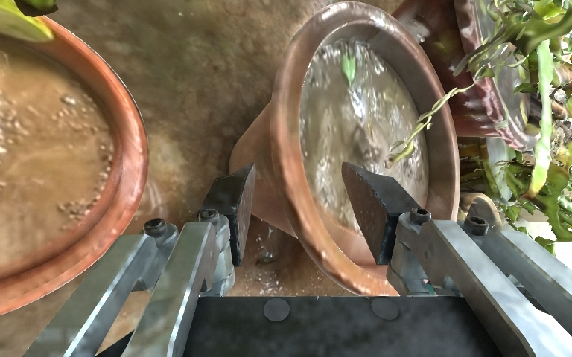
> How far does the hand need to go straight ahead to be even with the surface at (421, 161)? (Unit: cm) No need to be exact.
17 centimetres.
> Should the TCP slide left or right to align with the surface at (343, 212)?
Right.
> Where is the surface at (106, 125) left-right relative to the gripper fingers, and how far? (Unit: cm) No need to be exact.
Left by 15 centimetres.
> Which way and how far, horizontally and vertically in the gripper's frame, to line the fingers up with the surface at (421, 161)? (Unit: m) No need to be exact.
Right by 0.16 metres, then down by 0.07 metres.
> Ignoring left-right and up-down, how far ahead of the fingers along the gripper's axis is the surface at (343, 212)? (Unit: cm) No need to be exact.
7 centimetres.
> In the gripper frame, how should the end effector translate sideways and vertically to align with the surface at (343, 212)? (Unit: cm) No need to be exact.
Right by 5 centimetres, then down by 7 centimetres.
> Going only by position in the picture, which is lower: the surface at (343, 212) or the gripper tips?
The surface at (343, 212).
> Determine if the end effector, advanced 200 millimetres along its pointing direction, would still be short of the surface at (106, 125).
Nope.
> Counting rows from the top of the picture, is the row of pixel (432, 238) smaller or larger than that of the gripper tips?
Larger.
